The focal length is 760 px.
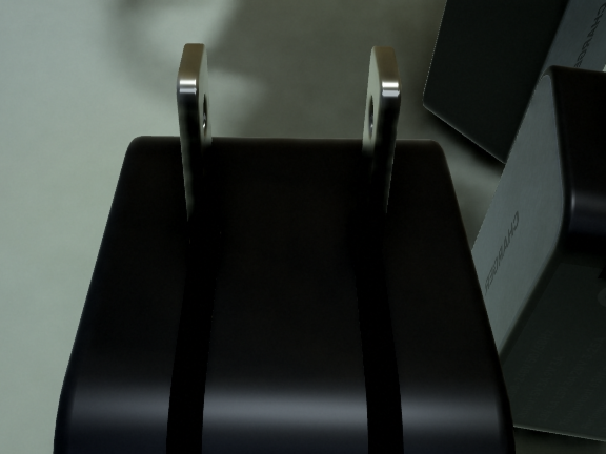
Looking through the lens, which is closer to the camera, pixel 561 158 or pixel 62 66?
pixel 561 158

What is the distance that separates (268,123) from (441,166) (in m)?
0.145

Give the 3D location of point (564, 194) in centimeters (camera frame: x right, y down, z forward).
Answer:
(3.7, -0.5, 10.8)

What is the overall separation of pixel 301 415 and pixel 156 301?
0.046ft

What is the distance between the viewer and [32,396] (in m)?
0.153

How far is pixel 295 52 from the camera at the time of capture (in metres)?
0.230

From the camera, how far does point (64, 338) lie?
162 millimetres

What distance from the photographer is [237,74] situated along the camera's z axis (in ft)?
0.727

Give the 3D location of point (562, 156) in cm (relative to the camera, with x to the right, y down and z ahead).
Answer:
(3.8, -1.1, 11.3)

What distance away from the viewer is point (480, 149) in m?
0.208

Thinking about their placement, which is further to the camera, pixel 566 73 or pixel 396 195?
pixel 566 73

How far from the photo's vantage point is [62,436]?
0.047 m

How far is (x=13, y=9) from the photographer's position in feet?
0.768

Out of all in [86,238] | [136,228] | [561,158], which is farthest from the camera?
[86,238]

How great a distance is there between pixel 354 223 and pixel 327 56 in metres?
0.176

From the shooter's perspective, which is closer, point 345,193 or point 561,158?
point 345,193

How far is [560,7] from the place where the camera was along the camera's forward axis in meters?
0.162

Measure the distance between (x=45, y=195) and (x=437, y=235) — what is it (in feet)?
0.483

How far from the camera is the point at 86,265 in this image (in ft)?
0.573

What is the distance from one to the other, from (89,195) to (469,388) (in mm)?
154

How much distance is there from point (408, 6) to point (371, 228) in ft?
0.689

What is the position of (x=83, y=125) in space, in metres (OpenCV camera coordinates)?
(-0.059, -0.027, 0.204)

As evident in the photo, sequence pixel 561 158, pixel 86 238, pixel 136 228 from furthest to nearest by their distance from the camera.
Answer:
pixel 86 238, pixel 561 158, pixel 136 228
